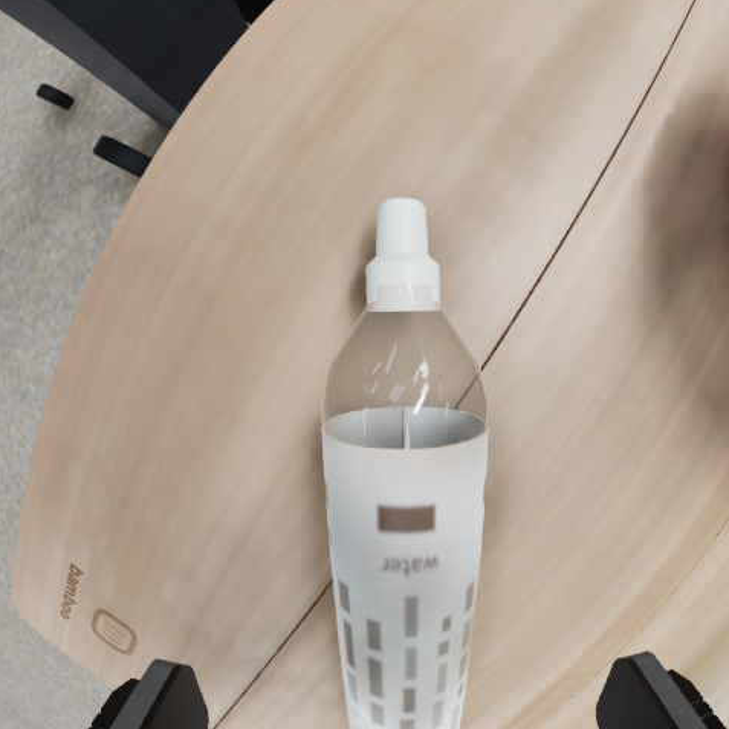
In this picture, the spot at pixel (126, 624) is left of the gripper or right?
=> Left
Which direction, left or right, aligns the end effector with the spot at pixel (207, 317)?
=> Left
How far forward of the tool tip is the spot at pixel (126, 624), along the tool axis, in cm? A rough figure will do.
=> Approx. 9 cm
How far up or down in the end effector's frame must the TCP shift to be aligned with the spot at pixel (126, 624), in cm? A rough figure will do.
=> Down 8 cm
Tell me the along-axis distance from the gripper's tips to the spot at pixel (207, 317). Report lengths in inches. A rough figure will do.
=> Approx. 3 in
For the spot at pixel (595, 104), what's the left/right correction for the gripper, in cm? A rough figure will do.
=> Right 8 cm
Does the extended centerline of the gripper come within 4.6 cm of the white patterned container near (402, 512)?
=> Yes
